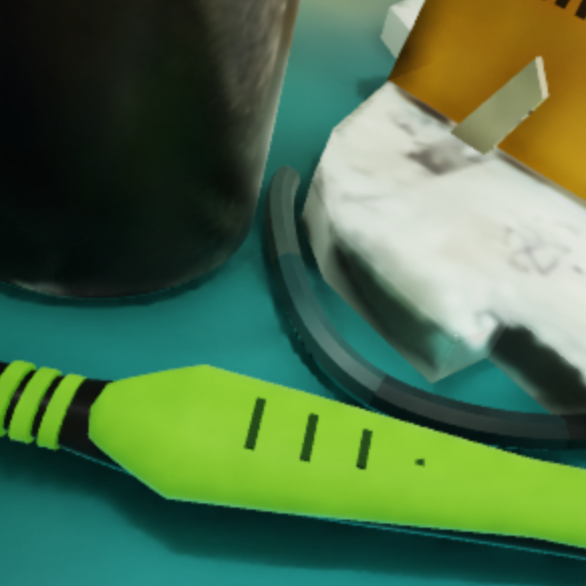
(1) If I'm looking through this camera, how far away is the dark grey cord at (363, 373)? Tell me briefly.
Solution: About 9.6 cm.
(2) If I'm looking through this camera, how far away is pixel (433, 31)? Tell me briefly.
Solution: About 15.1 cm.
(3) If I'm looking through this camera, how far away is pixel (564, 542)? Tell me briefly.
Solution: About 7.8 cm.
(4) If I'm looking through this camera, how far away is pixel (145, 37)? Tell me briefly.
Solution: About 7.2 cm.
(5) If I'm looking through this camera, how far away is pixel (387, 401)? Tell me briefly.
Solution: About 9.4 cm.
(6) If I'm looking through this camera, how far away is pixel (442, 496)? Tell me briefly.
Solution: About 7.4 cm.
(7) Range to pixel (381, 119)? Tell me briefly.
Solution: Approximately 14.7 cm.
